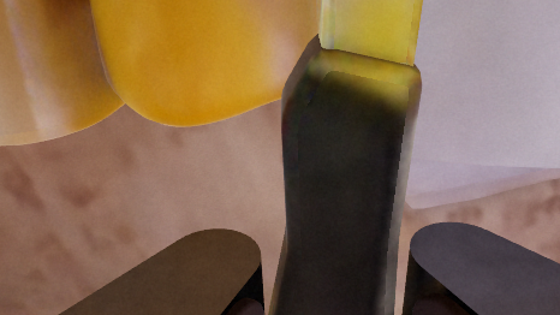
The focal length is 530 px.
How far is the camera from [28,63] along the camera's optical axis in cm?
21.3

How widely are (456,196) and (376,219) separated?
0.25m

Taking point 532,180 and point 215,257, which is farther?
point 532,180

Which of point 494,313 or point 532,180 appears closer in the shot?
point 494,313

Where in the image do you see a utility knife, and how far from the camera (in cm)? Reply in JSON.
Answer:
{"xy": [367, 79], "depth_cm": 9.3}

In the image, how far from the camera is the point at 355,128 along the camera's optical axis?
0.318 ft

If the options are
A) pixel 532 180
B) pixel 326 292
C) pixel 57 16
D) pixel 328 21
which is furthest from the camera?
pixel 532 180

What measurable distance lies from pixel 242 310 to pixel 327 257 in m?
0.02

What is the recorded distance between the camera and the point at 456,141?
230mm

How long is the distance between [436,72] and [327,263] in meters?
0.13

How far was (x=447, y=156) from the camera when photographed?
0.24 m

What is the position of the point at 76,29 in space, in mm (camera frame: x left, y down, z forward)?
(87, -54, 225)

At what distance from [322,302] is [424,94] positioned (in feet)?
0.43

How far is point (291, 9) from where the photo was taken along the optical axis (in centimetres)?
22.5

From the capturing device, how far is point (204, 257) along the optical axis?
0.360ft

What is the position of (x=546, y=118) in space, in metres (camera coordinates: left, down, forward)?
(-0.102, -0.015, 0.202)

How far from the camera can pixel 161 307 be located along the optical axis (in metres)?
0.10

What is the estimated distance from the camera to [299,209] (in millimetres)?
105
